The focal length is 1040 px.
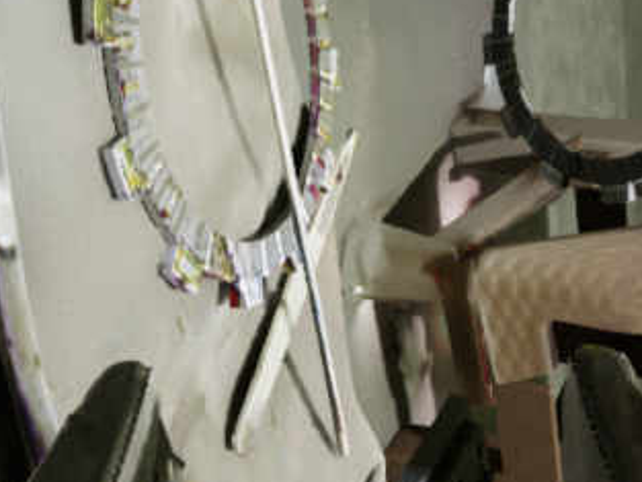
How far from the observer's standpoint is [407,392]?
3.921 feet

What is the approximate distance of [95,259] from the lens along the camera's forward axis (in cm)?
20.1

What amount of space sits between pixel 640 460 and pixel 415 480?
1.659ft

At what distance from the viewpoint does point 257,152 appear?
0.265m

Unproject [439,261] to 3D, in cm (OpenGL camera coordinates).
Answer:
(11.2, -1.8, -99.0)

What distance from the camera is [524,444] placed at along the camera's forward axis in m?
1.049

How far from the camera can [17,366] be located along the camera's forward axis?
0.188 metres

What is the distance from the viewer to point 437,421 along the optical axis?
61.7 centimetres

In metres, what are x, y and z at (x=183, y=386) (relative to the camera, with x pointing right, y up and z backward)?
(-0.031, -0.032, -0.243)

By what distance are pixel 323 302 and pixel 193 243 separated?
95mm

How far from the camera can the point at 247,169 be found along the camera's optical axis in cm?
25.7

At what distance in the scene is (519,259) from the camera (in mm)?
947

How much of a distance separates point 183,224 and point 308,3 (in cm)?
9.3

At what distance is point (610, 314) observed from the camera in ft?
3.056

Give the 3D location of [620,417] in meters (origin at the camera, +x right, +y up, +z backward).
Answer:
(0.025, -0.015, -0.090)
